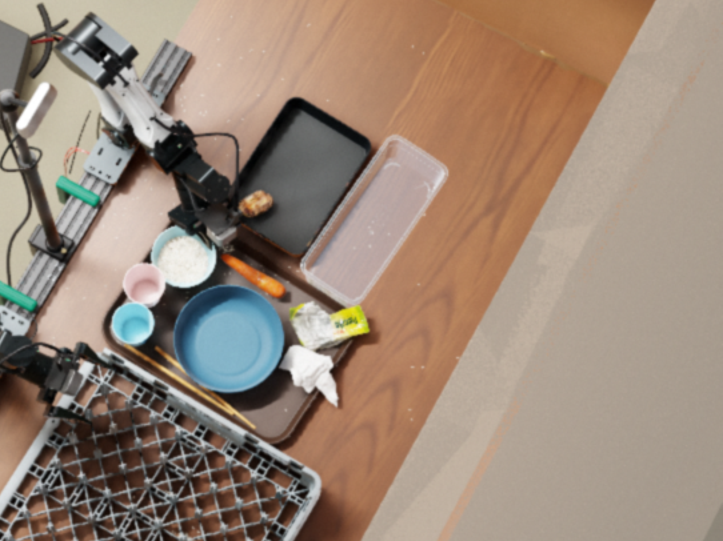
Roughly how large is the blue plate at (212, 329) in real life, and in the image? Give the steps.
Physical span ≈ 20.0 cm
Edge pixels: (189, 300), (266, 377)
Span in pixels = sqrt((266 - 189)^2 + (377 - 300)^2) = 109 px
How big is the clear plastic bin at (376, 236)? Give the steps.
Physical span ≈ 33.0 cm
Edge pixels: (323, 293), (422, 150)
Span in pixels = sqrt((422 - 323)^2 + (293 - 150)^2) = 174 px
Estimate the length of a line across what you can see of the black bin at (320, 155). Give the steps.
Physical span ≈ 26.3 cm
Edge pixels: (258, 234), (334, 117)
Span in pixels = sqrt((334 - 258)^2 + (234 - 117)^2) = 140 px
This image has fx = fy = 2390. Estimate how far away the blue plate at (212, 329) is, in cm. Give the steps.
Distance = focal length * physical span / span in pixels = 2390 * 20.0 / 109 = 438.5 cm
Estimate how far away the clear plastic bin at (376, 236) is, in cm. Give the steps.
Distance = focal length * physical span / span in pixels = 2390 * 33.0 / 174 = 453.3 cm
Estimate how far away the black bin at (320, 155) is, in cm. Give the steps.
Distance = focal length * physical span / span in pixels = 2390 * 26.3 / 140 = 449.0 cm
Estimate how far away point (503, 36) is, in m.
4.58
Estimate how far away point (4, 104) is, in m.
3.60
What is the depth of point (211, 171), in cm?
422.5
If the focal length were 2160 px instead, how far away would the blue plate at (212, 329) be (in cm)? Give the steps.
Distance = focal length * physical span / span in pixels = 2160 * 20.0 / 109 = 396.3 cm
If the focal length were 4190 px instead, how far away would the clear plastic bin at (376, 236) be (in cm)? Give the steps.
Distance = focal length * physical span / span in pixels = 4190 * 33.0 / 174 = 794.7 cm
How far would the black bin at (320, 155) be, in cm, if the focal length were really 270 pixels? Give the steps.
Distance = focal length * physical span / span in pixels = 270 * 26.3 / 140 = 50.7 cm
